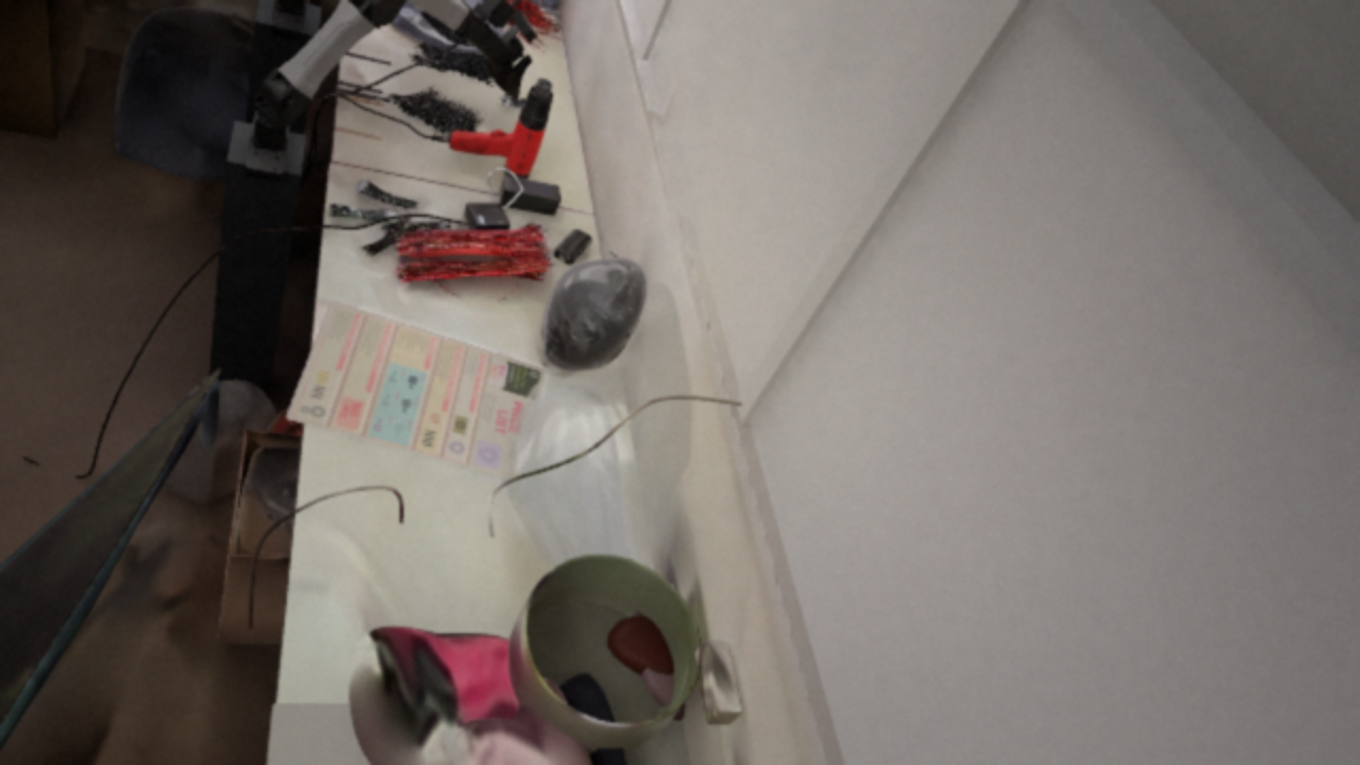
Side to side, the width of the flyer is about 0.4 m.
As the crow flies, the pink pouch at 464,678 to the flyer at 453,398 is 0.6 m.
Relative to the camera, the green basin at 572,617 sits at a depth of 1.6 m.
